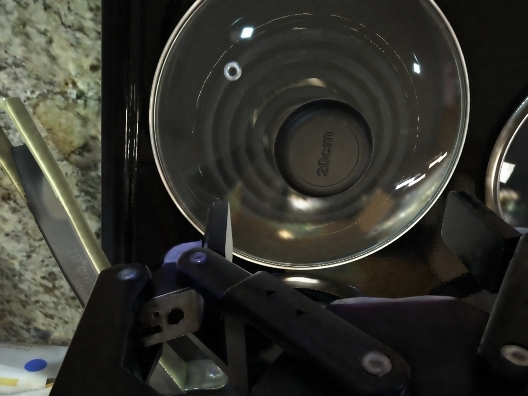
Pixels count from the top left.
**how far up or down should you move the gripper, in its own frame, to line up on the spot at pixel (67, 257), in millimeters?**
down: 32mm

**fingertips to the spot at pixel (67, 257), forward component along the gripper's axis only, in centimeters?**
1.4cm

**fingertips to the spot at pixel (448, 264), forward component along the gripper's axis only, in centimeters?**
12.9cm

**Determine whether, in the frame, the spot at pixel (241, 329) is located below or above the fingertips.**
below

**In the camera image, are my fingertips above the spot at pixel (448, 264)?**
yes

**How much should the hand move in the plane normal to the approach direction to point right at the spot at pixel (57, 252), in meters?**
left: 0.128m, then down: 0.029m

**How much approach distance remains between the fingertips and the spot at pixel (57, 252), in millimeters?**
14mm

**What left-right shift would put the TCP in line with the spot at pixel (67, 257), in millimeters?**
left: 124mm

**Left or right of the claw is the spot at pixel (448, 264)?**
right

